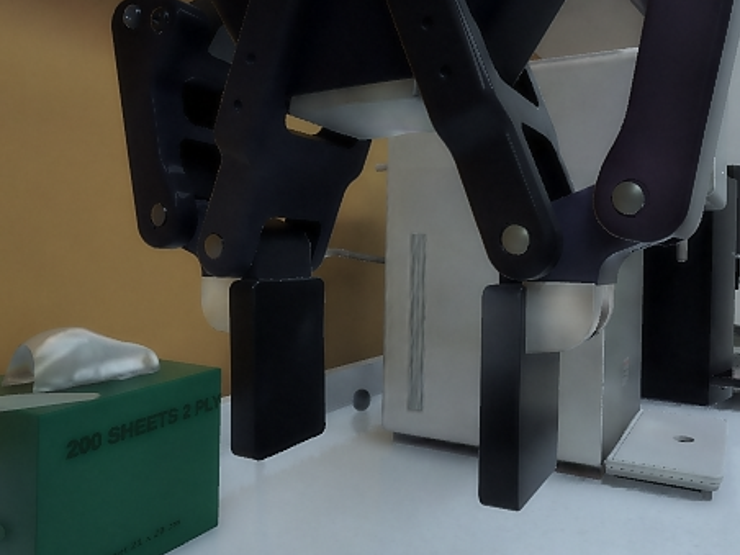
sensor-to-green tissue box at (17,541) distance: 37.4 centimeters
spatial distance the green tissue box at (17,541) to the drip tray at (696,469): 46.2 centimeters
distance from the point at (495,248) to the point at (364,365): 71.5 centimeters
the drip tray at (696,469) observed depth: 42.3 centimeters
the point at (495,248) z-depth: 8.6 centimeters
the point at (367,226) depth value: 80.6 centimeters
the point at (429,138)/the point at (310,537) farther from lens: the point at (429,138)
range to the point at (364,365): 79.1 centimeters
